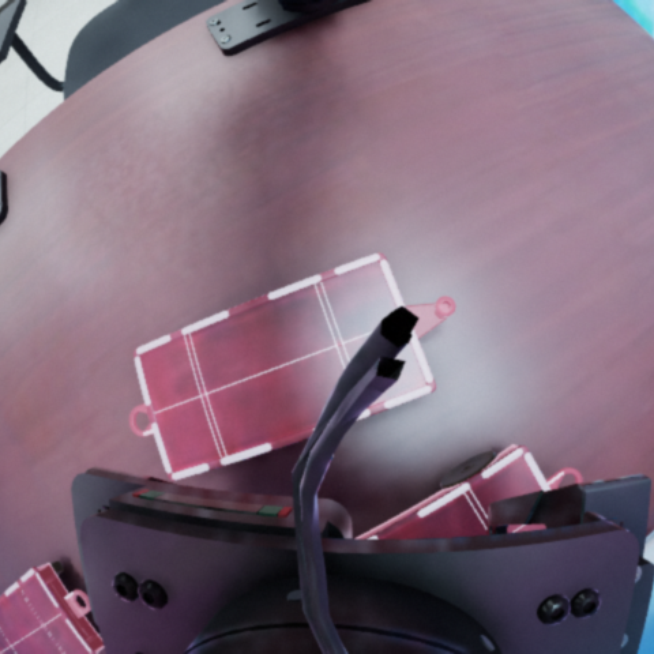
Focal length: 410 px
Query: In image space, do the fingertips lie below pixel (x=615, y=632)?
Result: No.
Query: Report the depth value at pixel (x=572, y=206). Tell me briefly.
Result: I'd say 0.261 m.
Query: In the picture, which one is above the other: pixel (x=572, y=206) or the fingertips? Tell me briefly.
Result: In the picture, pixel (x=572, y=206) is above the fingertips.
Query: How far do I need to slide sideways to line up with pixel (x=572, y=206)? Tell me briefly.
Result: 0.139 m right, approximately.
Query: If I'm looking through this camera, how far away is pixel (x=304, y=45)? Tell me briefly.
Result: That's 0.287 m.
